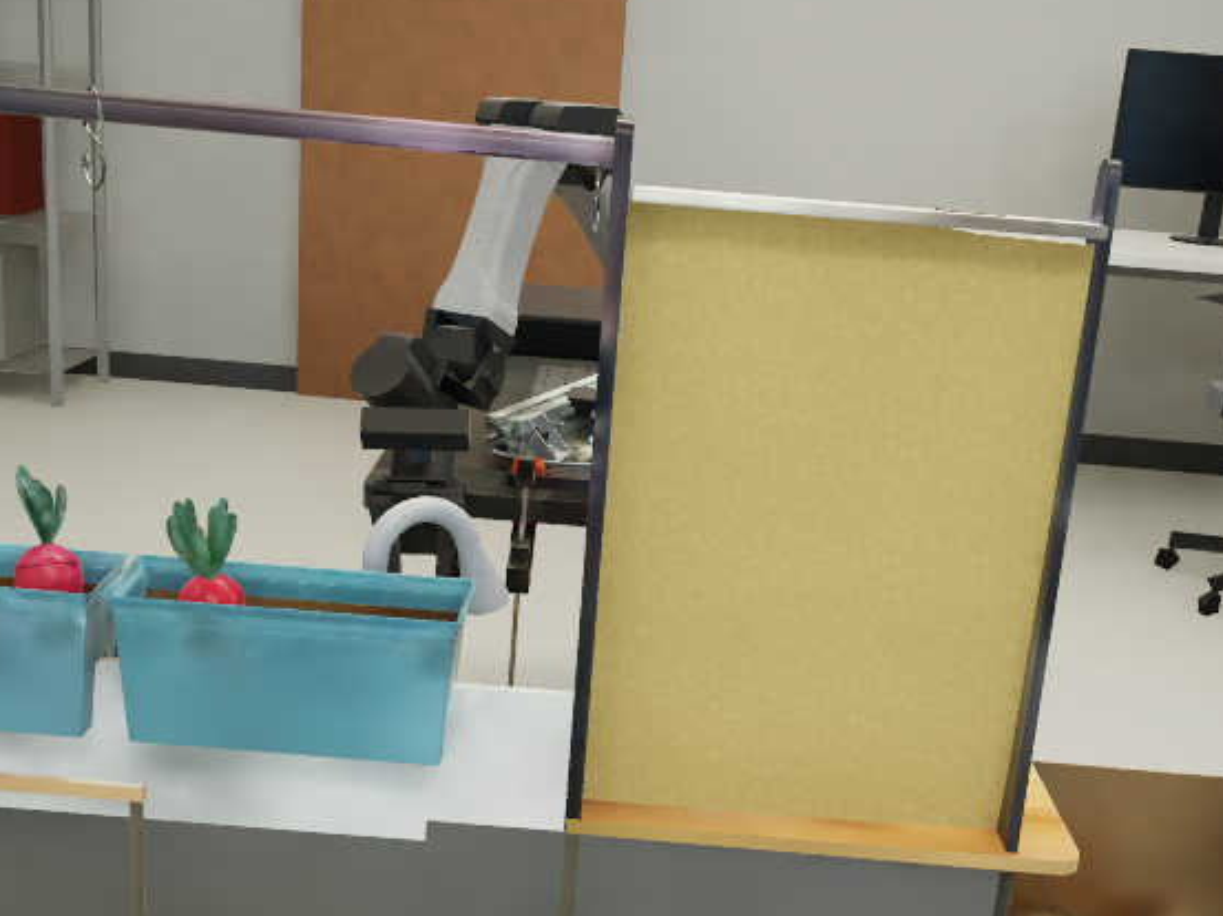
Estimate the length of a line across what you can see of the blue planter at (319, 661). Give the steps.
True span ~ 24.7 cm
Edge pixels: (117, 646), (457, 672)
Span in pixels = sqrt((457 - 117)**2 + (672 - 646)**2) = 341 px
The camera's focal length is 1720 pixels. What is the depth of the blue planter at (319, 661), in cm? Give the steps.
Depth = focal length * true span / span in pixels = 1720 * 24.7 / 341 = 124.6 cm
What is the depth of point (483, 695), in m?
1.293
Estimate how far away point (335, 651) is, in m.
1.243
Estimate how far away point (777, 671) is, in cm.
131.0
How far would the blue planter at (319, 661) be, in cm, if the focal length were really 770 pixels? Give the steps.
Depth = focal length * true span / span in pixels = 770 * 24.7 / 341 = 55.8 cm
